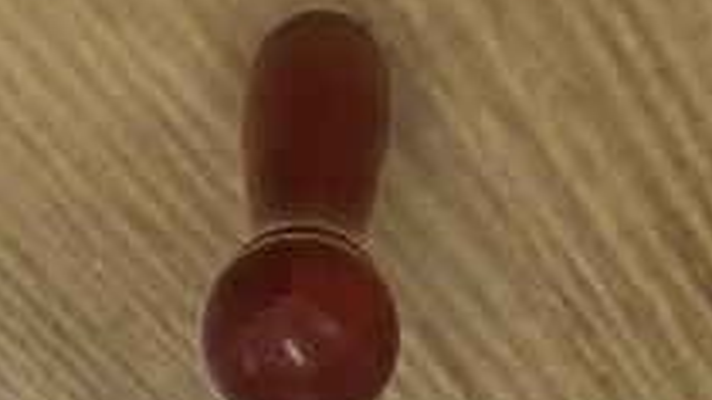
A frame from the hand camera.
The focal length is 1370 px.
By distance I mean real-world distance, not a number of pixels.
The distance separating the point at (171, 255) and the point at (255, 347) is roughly 8.0 cm.
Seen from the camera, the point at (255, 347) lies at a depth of 11.4 cm.
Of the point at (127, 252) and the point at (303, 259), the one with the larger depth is the point at (127, 252).
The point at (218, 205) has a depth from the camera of 18.8 cm.
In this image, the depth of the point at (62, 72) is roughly 17.9 cm.
